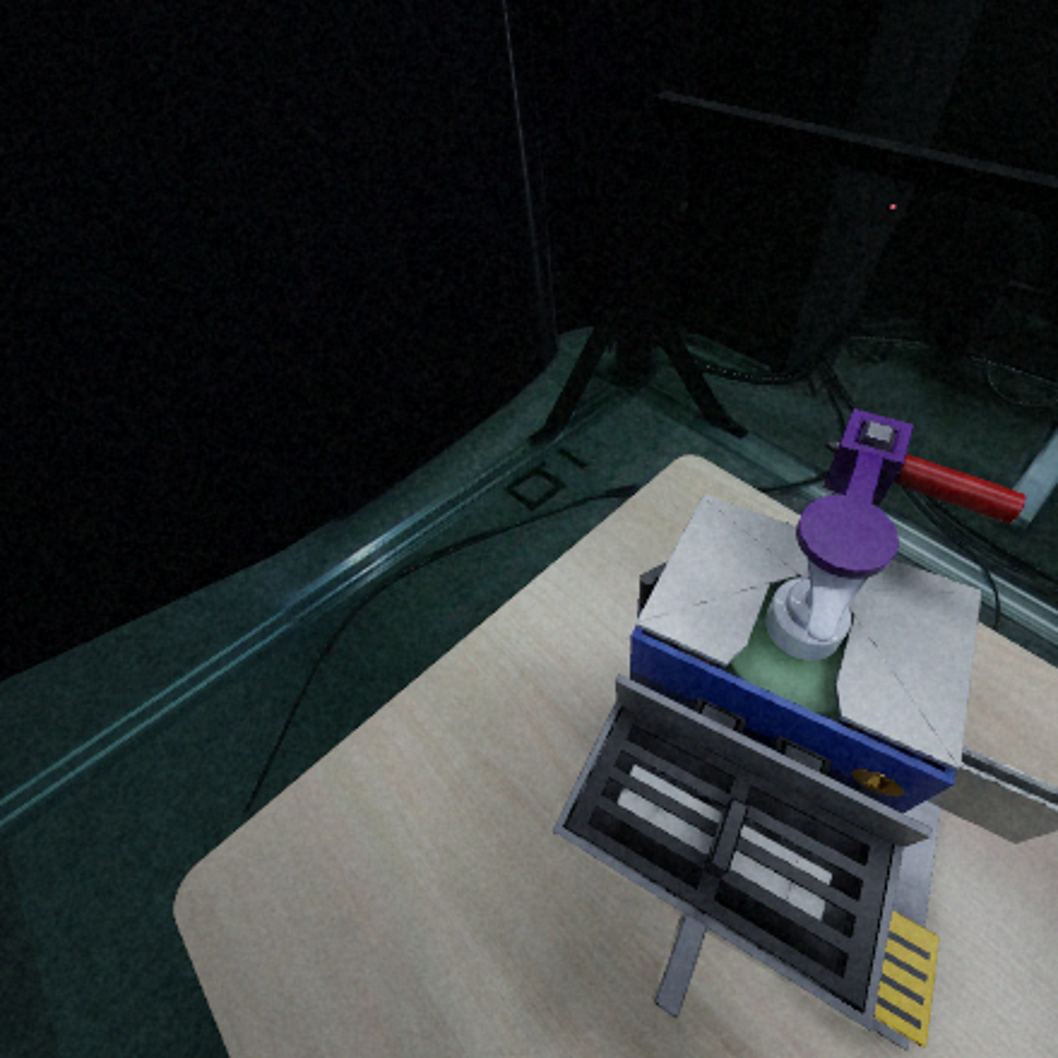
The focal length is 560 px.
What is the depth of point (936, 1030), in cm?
33.5
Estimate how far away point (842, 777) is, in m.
0.268
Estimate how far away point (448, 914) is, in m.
0.385
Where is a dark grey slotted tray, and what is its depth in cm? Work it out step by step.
Position in the image: (741, 811)
Edge pixels: (711, 918), (779, 786)
Apparent span = √((779 - 711)² + (918 - 786)²) = 148 px
Actual span ≈ 6.3 cm
Distance = focal length × actual span / apparent span = 560 × 6.3 / 148 = 23.8 cm
